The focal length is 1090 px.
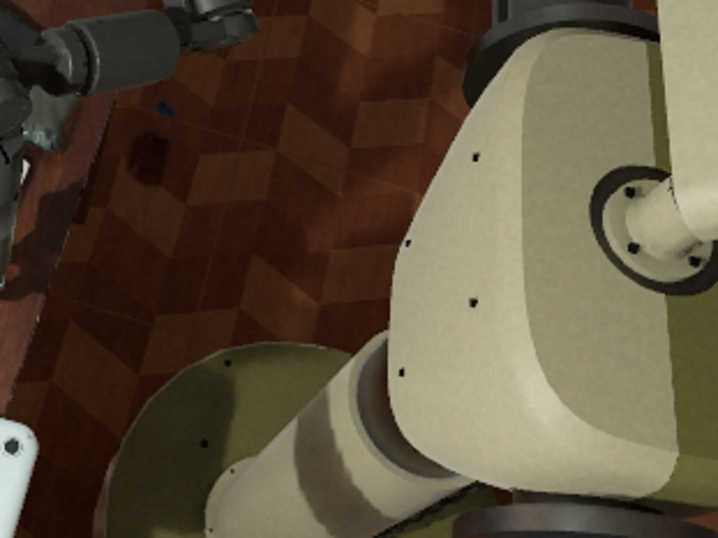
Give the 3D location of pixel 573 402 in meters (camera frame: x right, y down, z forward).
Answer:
(0.116, 0.074, 0.664)

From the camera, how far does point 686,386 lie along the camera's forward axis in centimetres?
69.1

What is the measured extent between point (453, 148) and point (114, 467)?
2.956ft

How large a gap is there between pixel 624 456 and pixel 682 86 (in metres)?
0.21

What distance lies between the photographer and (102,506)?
1551mm

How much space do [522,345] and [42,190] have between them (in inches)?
27.94

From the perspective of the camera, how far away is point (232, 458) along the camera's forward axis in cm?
160.8

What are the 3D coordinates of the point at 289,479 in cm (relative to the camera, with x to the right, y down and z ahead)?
(-8.0, 22.9, 122.9)

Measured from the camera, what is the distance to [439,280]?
31.45 inches

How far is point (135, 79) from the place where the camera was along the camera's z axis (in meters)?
0.91

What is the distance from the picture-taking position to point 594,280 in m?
0.70

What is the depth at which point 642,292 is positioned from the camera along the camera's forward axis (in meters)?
0.71

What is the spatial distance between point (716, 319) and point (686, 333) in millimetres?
25

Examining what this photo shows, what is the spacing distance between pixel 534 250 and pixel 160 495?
99.4 cm

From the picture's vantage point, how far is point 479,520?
27.71 inches

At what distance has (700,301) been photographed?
2.363 feet

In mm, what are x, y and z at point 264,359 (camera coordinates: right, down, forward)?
(-148, 136, 1685)
